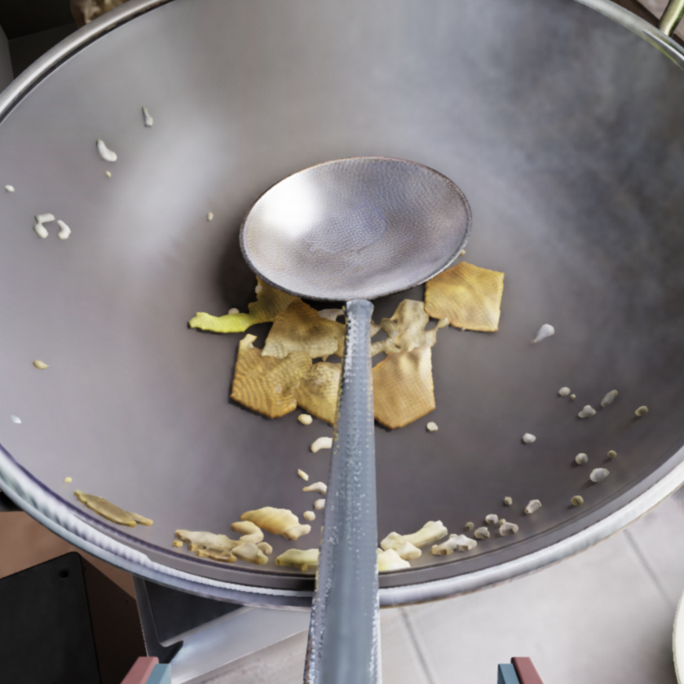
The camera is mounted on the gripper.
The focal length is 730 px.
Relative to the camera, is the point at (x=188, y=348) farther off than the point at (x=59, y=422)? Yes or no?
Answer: yes
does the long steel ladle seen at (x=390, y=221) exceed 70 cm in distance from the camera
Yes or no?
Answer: no
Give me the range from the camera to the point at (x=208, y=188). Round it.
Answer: about 43 cm
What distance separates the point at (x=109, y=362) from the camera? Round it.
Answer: about 36 cm
